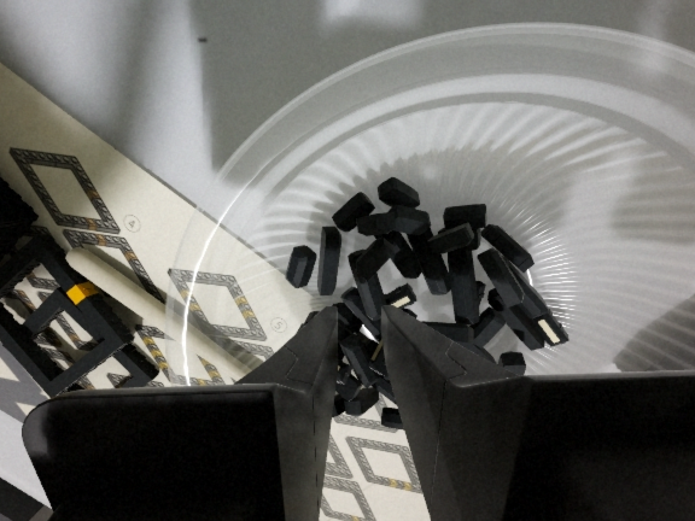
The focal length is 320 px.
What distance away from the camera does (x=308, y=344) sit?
77 mm

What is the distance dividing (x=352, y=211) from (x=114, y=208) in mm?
110

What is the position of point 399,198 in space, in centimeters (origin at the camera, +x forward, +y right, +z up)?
(10.8, 1.8, 2.1)

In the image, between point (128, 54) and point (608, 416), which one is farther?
point (128, 54)

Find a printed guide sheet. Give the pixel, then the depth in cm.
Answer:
(132,220), 14.4 cm

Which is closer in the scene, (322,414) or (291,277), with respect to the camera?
(322,414)

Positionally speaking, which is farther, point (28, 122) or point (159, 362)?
point (159, 362)

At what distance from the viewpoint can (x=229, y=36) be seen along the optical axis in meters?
0.117

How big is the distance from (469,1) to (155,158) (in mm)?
132

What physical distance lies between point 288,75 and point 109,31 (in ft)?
0.233

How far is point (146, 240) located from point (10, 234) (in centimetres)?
6.2

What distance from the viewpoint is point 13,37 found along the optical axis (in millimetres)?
128

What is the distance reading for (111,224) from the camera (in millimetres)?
146

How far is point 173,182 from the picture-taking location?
13.8cm

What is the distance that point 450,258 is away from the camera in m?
0.123

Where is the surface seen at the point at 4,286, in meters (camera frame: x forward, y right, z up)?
(0.154, -0.162, -0.012)

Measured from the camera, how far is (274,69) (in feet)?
0.390

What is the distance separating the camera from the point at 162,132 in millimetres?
132
